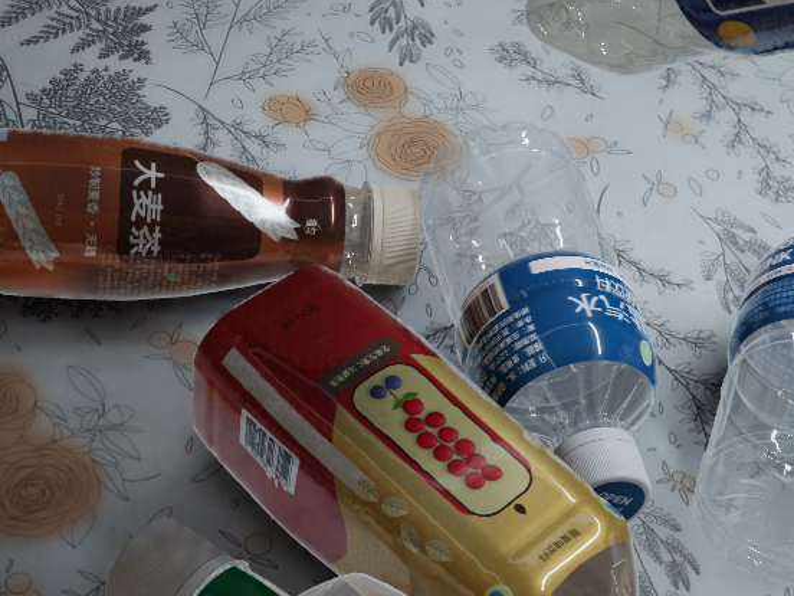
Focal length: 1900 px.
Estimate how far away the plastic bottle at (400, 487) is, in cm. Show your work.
True size ≈ 7.4 cm
Edges: (329, 567), (485, 393)
Size in the image = √((485 - 329)² + (567 - 393)²) = 234 px
Depth = focal length · true size / size in the image = 1900 · 7.4 / 234 = 60.1 cm
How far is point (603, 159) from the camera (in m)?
0.778
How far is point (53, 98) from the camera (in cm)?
76.7
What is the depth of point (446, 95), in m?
0.796
